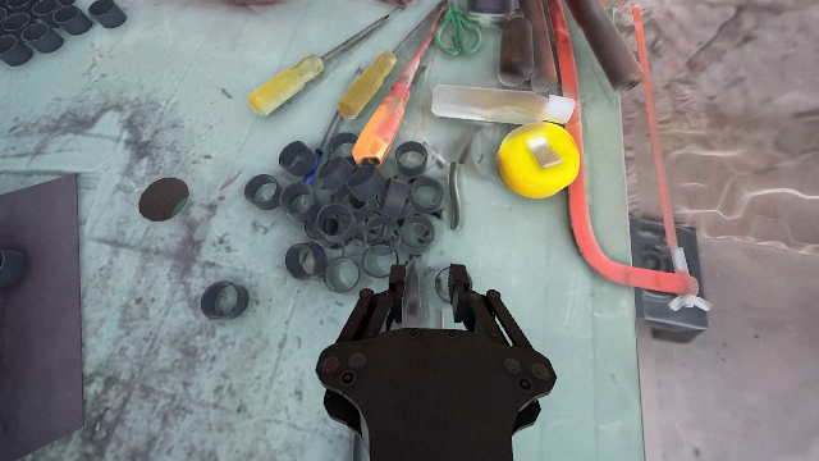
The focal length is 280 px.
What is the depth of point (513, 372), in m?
0.11
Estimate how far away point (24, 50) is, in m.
0.32
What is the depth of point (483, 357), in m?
0.11
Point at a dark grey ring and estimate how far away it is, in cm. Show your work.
Location: (291, 260)
Edge pixels: (285, 261), (327, 261)
Size in pixels = 327 - 285 = 42 px
Actual size: about 3.4 cm
Distance from the camera = focal length * actual size / size in pixels = 280 * 3.4 / 42 = 22.7 cm
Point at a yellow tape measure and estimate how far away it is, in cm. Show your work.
Location: (529, 147)
Edge pixels: (520, 127), (554, 193)
Size in pixels = sqrt((554 - 520)^2 + (193 - 127)^2) = 74 px
Actual size: about 6.5 cm
Distance from the camera = focal length * actual size / size in pixels = 280 * 6.5 / 74 = 24.6 cm
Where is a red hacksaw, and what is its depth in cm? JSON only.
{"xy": [603, 263], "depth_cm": 23.1}
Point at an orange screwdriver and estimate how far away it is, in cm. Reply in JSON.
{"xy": [373, 133], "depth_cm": 23.8}
